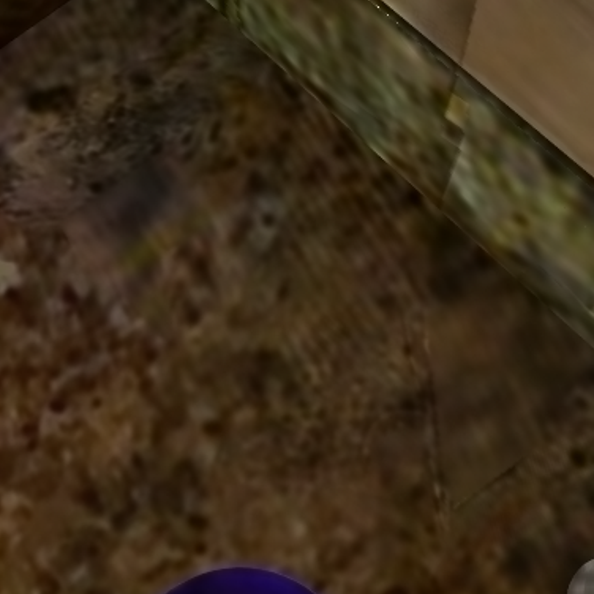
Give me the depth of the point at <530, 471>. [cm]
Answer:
32.5 cm
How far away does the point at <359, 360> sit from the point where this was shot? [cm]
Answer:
33.7 cm
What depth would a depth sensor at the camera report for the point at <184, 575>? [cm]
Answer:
30.7 cm
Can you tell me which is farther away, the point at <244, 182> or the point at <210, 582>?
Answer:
The point at <244, 182>
